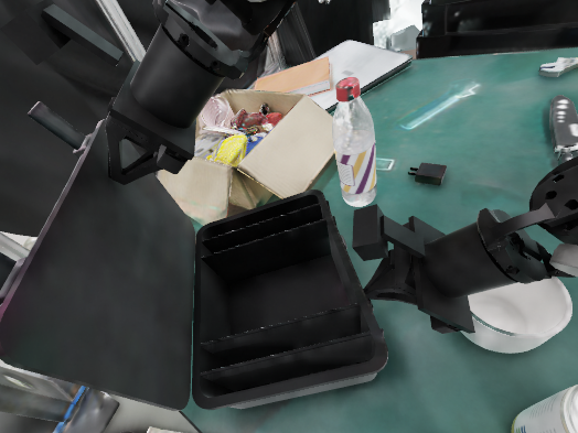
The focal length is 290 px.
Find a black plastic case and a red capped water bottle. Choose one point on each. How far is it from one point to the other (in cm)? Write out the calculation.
Black plastic case: pixel (258, 293), depth ≈ 47.2 cm
Red capped water bottle: pixel (353, 122), depth ≈ 40.5 cm
Gap across the image ≈ 28.9 cm
Depth gap = 47.2 − 40.5 = 6.7 cm
Distance = √(gap across the image² + depth gap²) = √(28.9² + 6.7²) = 29.7 cm
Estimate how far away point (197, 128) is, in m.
0.73
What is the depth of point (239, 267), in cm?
47.0
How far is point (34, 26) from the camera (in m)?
0.18
